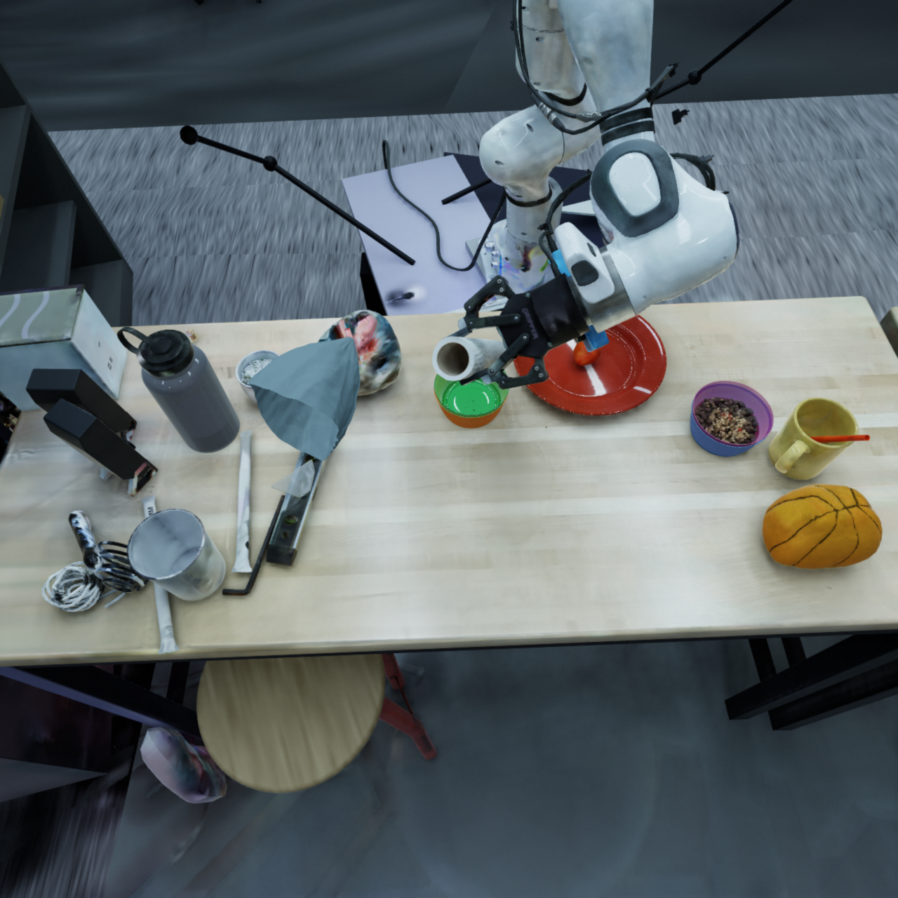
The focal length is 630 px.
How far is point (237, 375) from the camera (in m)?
1.013
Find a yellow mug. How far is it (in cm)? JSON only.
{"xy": [803, 424], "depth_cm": 96.1}
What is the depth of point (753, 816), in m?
1.549
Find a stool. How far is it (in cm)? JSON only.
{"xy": [280, 723], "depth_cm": 108.3}
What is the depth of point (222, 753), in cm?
106.1
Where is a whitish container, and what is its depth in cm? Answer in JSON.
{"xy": [183, 544], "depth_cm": 89.4}
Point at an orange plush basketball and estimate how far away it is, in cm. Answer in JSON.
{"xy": [795, 536], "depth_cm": 81.7}
